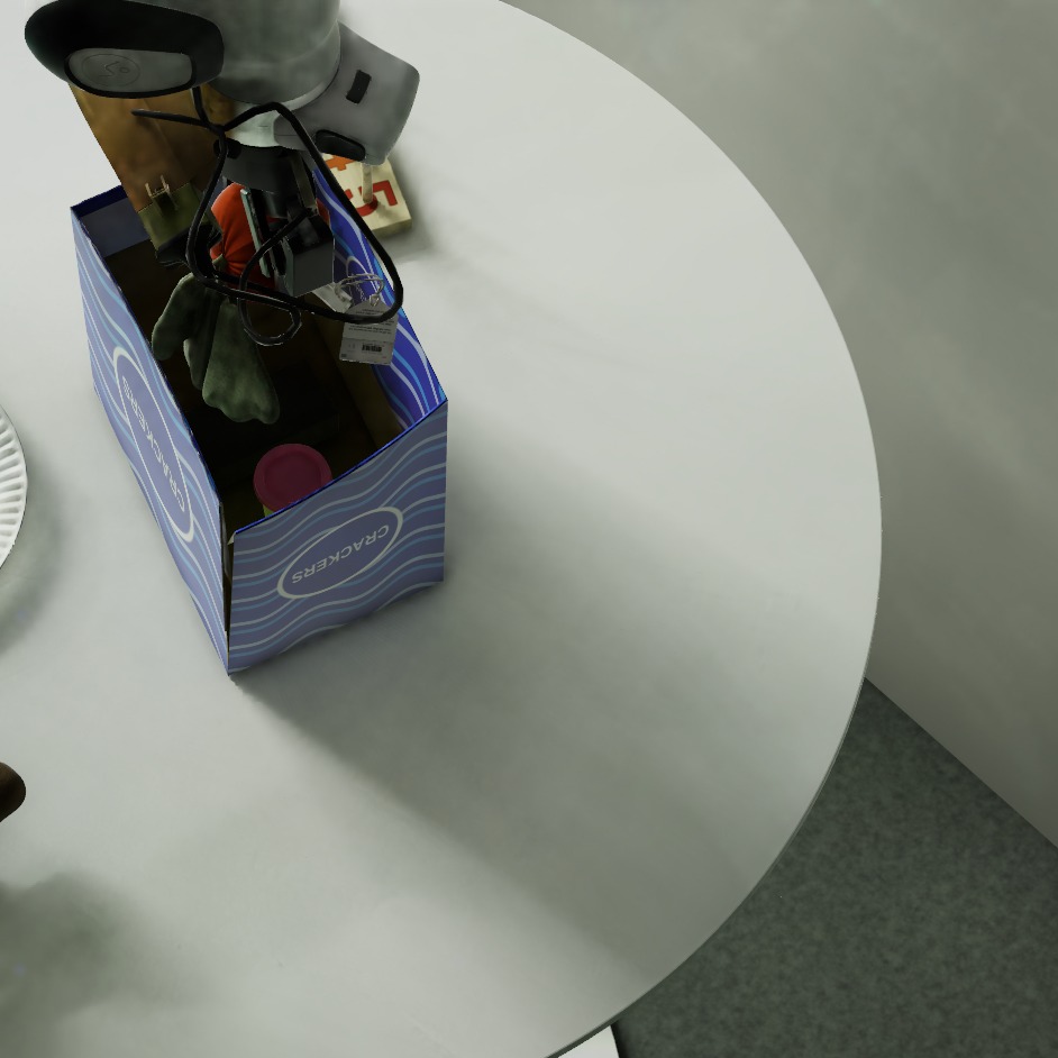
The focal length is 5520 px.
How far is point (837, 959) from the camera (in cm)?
471.4
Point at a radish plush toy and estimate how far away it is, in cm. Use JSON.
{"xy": [198, 312], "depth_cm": 342.1}
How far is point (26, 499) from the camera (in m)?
3.66
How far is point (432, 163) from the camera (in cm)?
382.0
